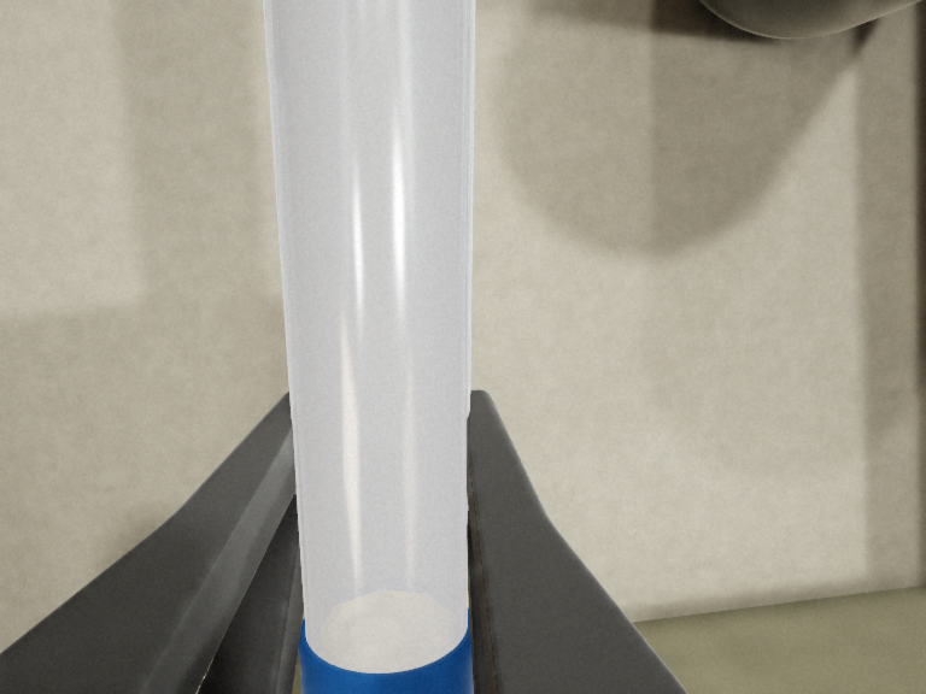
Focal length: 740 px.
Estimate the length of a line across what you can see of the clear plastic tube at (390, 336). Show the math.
True size ~ 2.3 cm
Opposite edges: (286, 336), (471, 336)
Size in the image = 471 - 286 = 185 px
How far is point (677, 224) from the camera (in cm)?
17.9
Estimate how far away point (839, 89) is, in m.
0.173
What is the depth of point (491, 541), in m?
0.073
